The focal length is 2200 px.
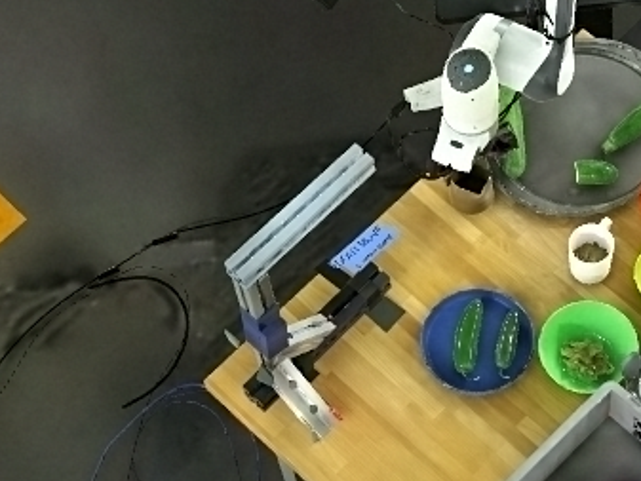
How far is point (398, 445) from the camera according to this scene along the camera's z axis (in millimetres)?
3512

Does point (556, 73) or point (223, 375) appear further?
point (223, 375)

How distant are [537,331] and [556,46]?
50.6 centimetres

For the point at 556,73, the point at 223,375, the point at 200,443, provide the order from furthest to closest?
1. the point at 200,443
2. the point at 223,375
3. the point at 556,73

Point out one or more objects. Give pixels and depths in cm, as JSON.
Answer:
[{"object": "blue dish", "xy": [493, 301], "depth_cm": 360.3}]

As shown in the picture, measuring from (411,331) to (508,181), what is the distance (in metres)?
0.31

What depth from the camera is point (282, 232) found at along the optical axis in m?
3.20

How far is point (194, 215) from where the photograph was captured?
457.9 cm

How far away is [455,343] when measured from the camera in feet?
11.64

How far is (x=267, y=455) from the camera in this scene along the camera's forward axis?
14.218ft

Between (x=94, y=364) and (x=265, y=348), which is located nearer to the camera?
(x=265, y=348)

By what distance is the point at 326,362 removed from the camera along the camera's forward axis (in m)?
3.59

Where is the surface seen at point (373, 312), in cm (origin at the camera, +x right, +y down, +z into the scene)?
(8.8, 11.9, 361.7)

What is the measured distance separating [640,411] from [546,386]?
20.6 centimetres

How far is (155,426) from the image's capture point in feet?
14.38

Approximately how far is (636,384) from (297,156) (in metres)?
1.31

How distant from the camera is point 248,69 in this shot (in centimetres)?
472.0

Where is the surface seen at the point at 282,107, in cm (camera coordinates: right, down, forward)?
(-8.1, -28.2, 467.2)
